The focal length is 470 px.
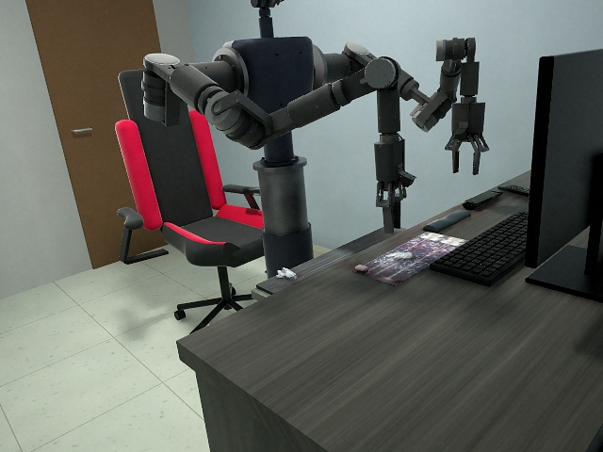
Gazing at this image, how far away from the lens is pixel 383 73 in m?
0.910

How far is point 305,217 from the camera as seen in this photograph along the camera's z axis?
1658 millimetres

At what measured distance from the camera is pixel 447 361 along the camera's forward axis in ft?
2.386

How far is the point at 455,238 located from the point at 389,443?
703mm

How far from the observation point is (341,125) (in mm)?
2817

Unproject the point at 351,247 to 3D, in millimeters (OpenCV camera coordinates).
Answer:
(158, 67, 1489)

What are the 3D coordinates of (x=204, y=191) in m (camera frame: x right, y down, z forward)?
(-0.556, -0.198, 2.732)

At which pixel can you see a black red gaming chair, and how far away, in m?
[187, 199], 2.662 m

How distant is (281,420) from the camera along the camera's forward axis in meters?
0.644

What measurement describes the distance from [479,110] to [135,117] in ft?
5.909

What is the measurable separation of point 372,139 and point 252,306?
6.251 ft

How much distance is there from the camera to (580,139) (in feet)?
2.556

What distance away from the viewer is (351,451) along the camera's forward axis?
576mm

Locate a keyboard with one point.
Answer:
[477,263]

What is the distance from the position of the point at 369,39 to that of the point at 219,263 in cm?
140.4

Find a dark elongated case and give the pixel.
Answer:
(432, 228)

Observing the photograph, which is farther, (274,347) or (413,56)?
(413,56)

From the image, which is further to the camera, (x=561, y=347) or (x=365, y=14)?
(x=365, y=14)

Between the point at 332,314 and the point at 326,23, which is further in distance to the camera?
the point at 326,23

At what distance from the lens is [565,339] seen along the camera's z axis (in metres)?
0.754
